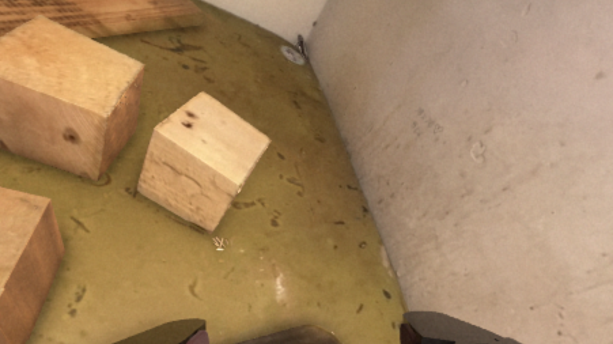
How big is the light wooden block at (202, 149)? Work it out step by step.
Physical span ≈ 11.0 cm
Edge pixels: (166, 209), (228, 109)
Apparent span = √((228 - 166)² + (209 - 109)²) = 118 px
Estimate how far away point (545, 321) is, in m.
0.265
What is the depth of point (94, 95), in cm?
21.8
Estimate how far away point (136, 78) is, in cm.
25.0
